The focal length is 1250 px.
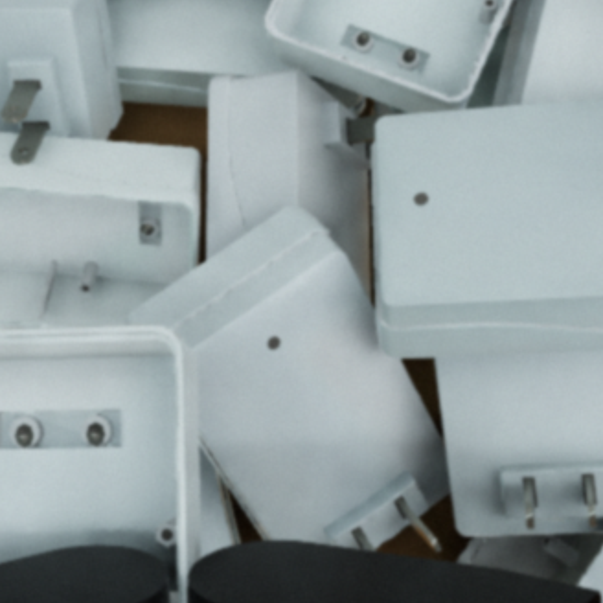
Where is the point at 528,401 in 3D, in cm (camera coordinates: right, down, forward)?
(5.1, 2.2, 28.8)

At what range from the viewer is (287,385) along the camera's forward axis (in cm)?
28.7

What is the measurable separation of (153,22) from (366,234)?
83 mm

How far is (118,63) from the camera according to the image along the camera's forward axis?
0.34 m

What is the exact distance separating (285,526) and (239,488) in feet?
0.06

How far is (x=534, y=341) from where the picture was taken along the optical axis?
27.7 cm

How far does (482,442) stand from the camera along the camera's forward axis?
0.961ft

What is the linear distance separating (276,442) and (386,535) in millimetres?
43

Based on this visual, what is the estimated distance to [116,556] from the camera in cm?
19.2

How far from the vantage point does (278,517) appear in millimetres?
305

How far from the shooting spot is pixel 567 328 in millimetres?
272

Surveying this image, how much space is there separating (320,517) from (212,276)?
6.7 centimetres

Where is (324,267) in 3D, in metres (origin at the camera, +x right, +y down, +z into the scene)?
(0.005, -0.008, 0.280)

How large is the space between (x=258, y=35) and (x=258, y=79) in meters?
0.03

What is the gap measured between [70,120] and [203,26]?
0.157ft

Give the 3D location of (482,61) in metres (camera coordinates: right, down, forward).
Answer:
(0.042, -0.055, 0.290)

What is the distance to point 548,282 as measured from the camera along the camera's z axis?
26.3 centimetres

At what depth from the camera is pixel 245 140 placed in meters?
0.31
